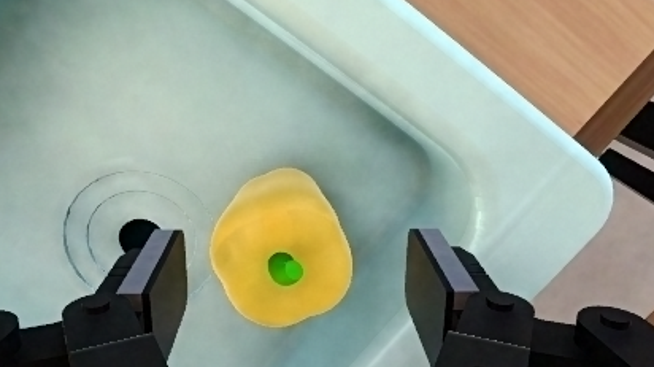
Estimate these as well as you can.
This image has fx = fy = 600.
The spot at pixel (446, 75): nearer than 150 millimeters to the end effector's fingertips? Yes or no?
Yes.
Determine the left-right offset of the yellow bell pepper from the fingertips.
1 millimeter right, more or less.
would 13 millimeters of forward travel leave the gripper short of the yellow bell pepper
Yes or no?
Yes.
